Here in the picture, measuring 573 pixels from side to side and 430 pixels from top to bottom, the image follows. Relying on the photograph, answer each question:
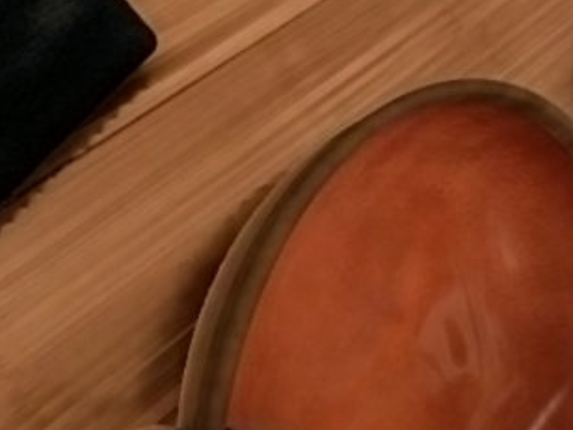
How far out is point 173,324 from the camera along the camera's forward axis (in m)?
0.192

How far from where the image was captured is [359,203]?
192mm

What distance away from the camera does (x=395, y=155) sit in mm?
188

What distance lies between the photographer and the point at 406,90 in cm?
25.4

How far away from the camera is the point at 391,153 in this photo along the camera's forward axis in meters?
0.186

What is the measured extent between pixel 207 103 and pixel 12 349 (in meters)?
0.116

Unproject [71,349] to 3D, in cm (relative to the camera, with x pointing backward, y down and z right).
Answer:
(-17.1, 4.8, -7.8)

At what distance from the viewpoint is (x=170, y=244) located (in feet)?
0.630

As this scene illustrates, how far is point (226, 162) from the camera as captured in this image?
205 mm

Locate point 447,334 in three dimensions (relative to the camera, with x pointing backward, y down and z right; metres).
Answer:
(-0.232, 0.049, 0.061)

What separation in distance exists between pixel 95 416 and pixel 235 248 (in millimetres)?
97

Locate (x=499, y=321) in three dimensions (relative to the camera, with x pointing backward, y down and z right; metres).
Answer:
(-0.247, 0.046, 0.085)

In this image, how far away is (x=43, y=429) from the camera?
0.166 m

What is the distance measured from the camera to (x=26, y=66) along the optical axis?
141 mm

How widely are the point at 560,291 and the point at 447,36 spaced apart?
4.84 inches
